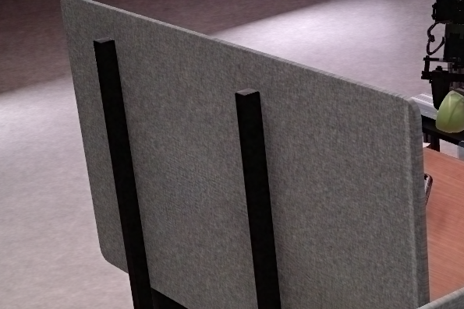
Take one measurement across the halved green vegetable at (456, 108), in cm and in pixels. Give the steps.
Real size ≈ 5.0 cm
Edges: (445, 132), (463, 95)
Apparent size = √((463 − 445)² + (132 − 95)²) = 41 px
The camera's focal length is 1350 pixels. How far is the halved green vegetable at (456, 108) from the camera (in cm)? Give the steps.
Depth = focal length × real size / apparent size = 1350 × 5.0 / 41 = 164.6 cm
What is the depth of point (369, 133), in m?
1.350
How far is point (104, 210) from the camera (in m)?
1.882
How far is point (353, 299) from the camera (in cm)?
147.0
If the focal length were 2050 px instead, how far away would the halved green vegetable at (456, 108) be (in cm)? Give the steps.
Depth = focal length × real size / apparent size = 2050 × 5.0 / 41 = 250.0 cm
